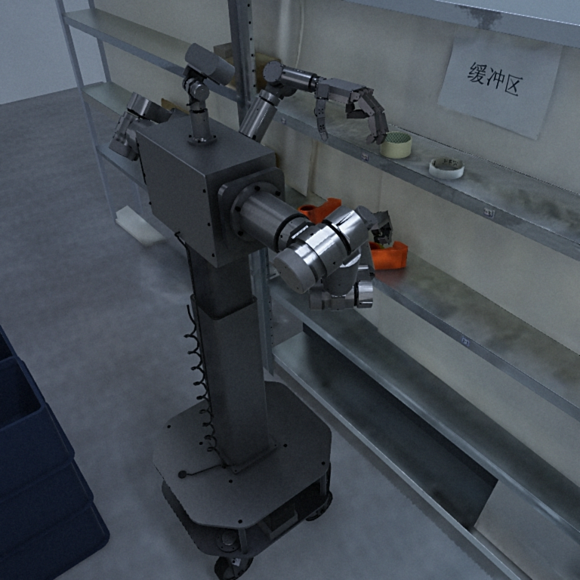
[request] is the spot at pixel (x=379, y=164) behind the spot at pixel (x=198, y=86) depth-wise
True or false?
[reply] True
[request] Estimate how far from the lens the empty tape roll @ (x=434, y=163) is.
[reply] Approx. 144 cm
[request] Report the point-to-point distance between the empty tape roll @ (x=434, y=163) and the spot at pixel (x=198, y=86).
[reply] Approx. 64 cm
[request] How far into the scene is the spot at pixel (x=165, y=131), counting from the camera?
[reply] Approx. 128 cm
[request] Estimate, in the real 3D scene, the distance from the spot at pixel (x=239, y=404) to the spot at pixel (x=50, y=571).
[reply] Approx. 99 cm
